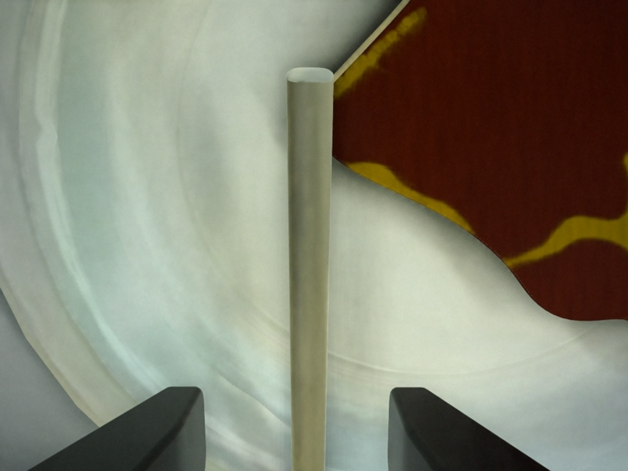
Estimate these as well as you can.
how much do i slide the jaws over and up or down so they're lined up on the wooden stick at (307, 108)
[centimeters] Round it. Say it as you would aloud. Right: zero centimetres and up: four centimetres
In the wrist view, how should the gripper be shifted to sit in line with pixel (18, 62), in centimeters? Round it. Say it as you would aloud. Left: four centimetres and up: four centimetres
How far across, left or right, is pixel (539, 369) from the jaws, in centimeters? Round it. Say it as you would aloud. Right: five centimetres
How far from the tips of my gripper is pixel (313, 397), in centimeters? Round it. Say it as you would aloud. Two centimetres
